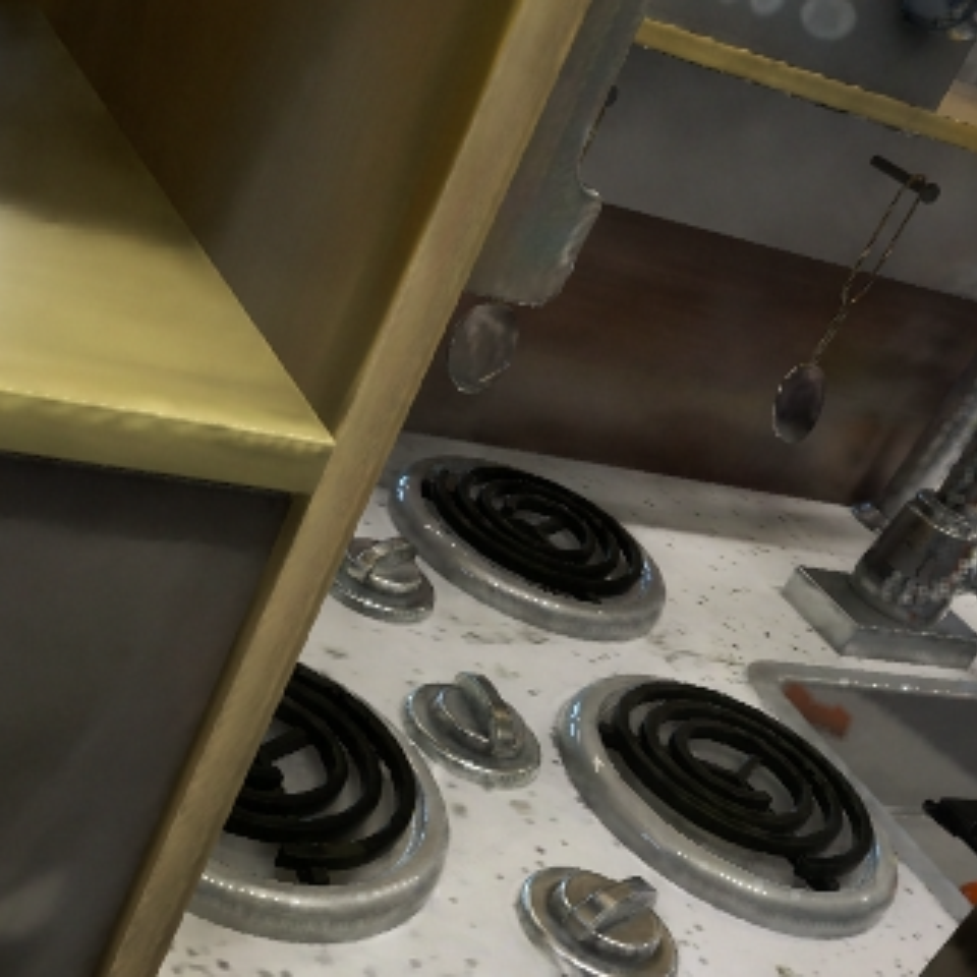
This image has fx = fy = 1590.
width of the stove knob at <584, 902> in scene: 2 centimeters
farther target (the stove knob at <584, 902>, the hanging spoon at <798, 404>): the hanging spoon
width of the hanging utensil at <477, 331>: 4 centimeters
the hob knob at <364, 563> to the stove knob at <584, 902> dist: 18 centimeters
